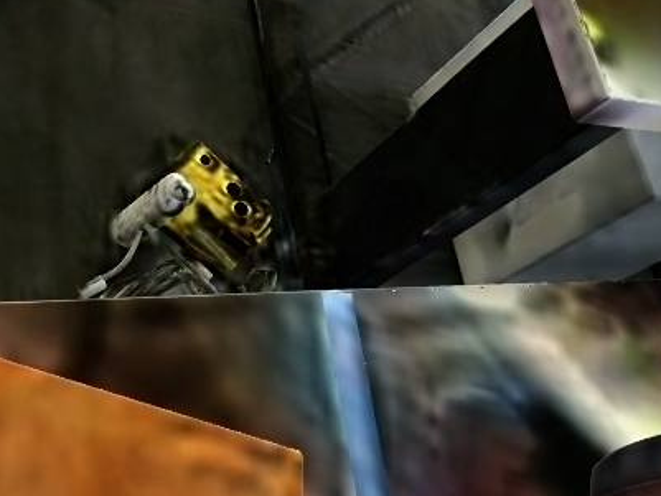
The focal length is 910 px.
point (154,411) depth estimate ... 0.463 m.
estimated 3D distance, point (431,417) to point (173,61) ... 0.910 m.
direct distance point (411,381)–point (83,369) ... 0.222 m.
